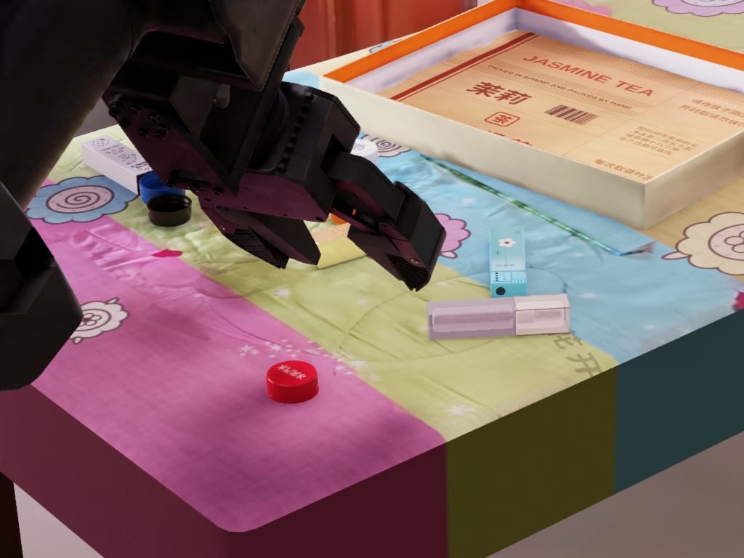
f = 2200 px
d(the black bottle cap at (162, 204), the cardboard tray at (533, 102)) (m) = 0.31
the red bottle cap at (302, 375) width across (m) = 0.03
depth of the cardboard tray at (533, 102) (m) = 1.65
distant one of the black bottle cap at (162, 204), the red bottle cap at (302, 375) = black bottle cap
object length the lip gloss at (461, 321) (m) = 0.05
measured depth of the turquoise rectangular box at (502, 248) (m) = 1.42
